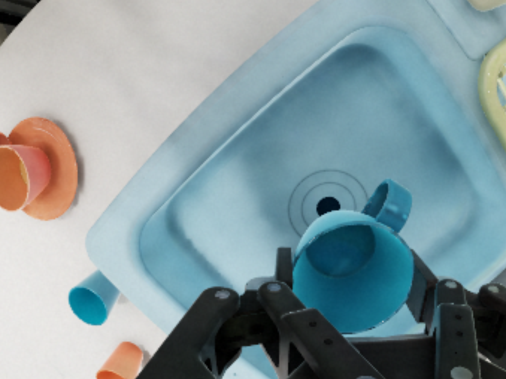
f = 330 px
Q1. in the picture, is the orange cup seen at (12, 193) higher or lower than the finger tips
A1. Higher.

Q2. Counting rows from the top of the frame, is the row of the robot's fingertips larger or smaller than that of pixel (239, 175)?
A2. Larger.

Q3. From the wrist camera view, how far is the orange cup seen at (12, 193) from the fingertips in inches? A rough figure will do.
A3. Around 12 in.

